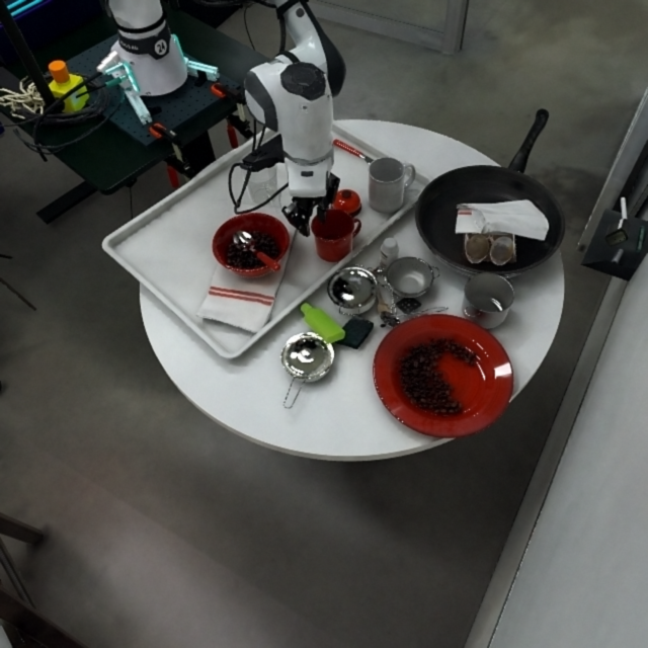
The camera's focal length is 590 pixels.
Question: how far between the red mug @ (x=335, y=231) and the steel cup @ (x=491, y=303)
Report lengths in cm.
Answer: approximately 37 cm

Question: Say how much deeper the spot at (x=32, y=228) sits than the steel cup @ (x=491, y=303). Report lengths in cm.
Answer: approximately 118 cm

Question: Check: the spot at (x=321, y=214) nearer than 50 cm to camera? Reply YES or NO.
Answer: NO

